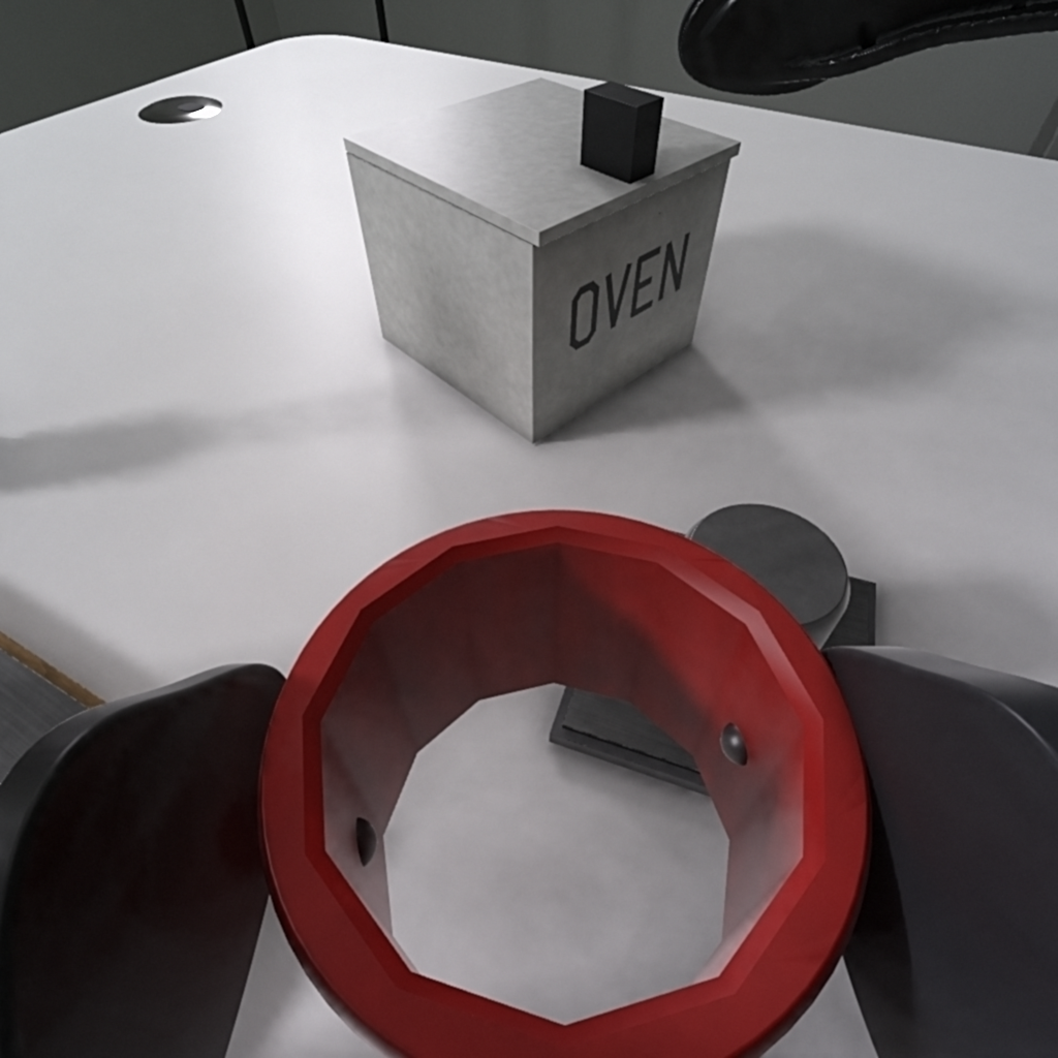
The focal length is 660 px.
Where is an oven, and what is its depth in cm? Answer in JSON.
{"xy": [573, 229], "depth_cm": 22.3}
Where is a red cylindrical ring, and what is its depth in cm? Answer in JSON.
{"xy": [483, 588], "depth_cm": 8.9}
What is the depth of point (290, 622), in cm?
22.7
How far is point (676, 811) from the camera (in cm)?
18.5
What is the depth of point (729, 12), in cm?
16.7
